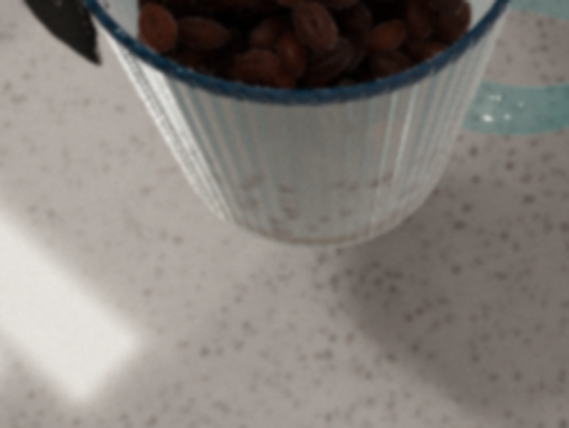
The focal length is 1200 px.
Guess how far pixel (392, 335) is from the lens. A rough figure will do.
37 centimetres
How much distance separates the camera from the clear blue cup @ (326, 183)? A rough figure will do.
24 centimetres
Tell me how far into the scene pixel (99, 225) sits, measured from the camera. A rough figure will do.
39 centimetres
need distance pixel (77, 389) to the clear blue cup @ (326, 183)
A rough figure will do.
16 centimetres
